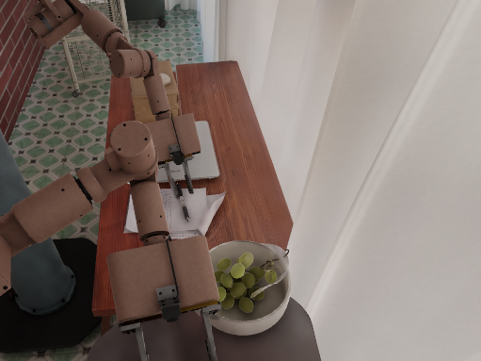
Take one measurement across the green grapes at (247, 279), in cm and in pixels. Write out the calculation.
Actual size: about 9.5 cm
Edge pixels: (225, 258), (264, 296)
Size in the image = sqrt((264 - 225)^2 + (296 - 258)^2) = 54 px
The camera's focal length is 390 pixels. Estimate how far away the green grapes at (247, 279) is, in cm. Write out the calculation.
Depth = focal length * actual size / size in the image = 390 * 9.5 / 54 = 68.6 cm
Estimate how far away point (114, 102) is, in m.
1.354
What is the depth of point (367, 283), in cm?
56.5
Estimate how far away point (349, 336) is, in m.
0.701
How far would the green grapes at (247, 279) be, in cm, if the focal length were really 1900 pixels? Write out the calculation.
Depth = focal length * actual size / size in the image = 1900 * 9.5 / 54 = 334.3 cm
